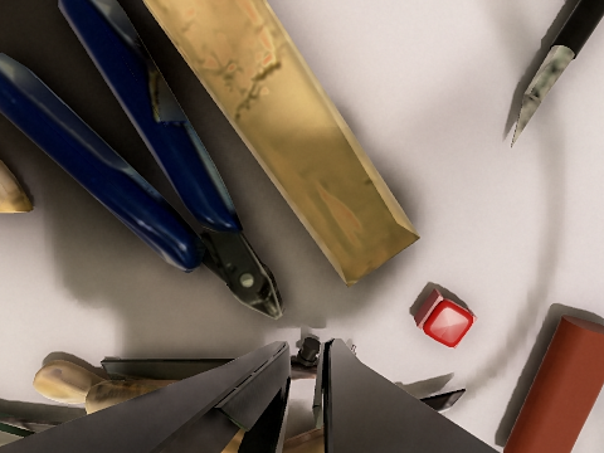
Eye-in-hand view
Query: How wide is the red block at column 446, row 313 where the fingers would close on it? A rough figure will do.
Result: about 2 cm
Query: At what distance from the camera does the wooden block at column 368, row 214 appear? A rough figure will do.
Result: about 10 cm
